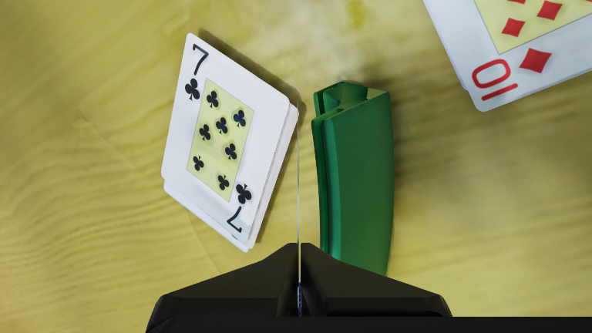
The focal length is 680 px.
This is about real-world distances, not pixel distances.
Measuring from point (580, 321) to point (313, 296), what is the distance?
4.7cm

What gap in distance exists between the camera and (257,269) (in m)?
0.132

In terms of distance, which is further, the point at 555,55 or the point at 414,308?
the point at 555,55

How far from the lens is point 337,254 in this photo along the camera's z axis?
25.6 centimetres

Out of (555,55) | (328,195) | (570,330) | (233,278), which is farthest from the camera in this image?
(328,195)

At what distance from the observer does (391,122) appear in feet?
0.874

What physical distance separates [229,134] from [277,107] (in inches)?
1.38

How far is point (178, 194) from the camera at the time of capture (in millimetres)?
363

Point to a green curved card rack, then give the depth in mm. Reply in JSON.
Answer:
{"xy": [350, 188], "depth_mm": 252}

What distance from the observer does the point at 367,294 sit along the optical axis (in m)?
0.106

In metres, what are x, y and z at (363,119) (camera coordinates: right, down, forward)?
(0.025, -0.018, 0.251)

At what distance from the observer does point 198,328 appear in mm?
97

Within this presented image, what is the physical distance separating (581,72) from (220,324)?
0.163m

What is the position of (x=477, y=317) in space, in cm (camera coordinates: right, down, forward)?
(2.7, 2.2, 9.9)

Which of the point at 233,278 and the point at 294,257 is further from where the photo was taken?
the point at 294,257

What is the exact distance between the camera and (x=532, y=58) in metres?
0.222

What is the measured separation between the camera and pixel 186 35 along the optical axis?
0.311 m
